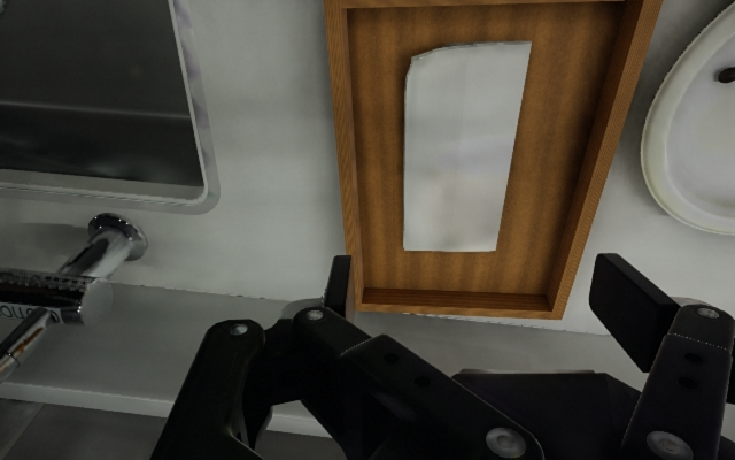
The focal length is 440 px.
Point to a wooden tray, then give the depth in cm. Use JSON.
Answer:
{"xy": [596, 171], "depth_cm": 24.0}

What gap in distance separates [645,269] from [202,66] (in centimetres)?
32.0

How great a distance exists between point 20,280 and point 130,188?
0.089 metres

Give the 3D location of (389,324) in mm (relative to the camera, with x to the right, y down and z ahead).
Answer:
(18, 75, 344)

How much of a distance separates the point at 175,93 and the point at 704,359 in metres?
0.425

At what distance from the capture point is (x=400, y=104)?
0.246m

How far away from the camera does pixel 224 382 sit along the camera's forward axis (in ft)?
0.296

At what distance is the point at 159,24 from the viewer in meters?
0.366

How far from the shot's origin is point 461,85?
0.760 ft

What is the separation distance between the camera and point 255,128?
27.2 centimetres

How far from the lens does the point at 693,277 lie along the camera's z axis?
30.6 cm

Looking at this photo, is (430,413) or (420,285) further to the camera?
(420,285)

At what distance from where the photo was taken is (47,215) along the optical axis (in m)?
0.331

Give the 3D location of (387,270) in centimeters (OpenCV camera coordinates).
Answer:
(1.5, 3.0, 32.0)

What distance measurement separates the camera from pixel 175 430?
7.8 centimetres

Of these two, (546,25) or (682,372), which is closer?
(682,372)

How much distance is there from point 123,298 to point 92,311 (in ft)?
0.265

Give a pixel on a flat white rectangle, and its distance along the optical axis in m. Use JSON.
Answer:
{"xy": [465, 186], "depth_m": 0.268}

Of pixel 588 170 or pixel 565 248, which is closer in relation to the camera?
pixel 588 170
